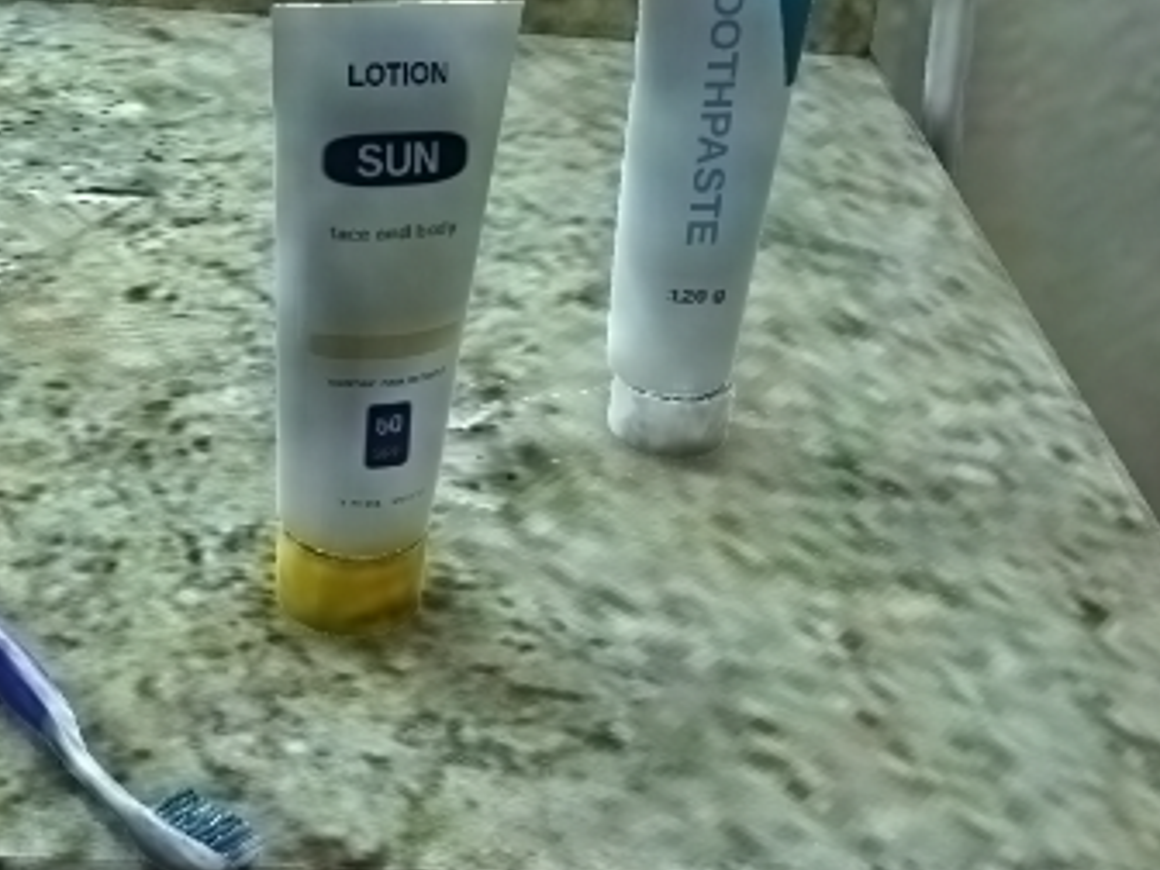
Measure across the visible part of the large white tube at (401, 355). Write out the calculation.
Real size ≈ 13.8 cm
Edge pixels: (396, 3), (404, 548)
Size in the image = √((404 − 396)² + (548 − 3)²) = 545 px
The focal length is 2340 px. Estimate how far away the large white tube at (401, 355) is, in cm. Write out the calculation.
Depth = focal length × real size ÷ size in the image = 2340 × 13.8 ÷ 545 = 59.3 cm
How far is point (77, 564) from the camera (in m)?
0.60
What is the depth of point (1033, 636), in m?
0.61
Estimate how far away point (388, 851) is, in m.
0.51
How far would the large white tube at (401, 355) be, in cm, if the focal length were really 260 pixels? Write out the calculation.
Depth = focal length × real size ÷ size in the image = 260 × 13.8 ÷ 545 = 6.6 cm
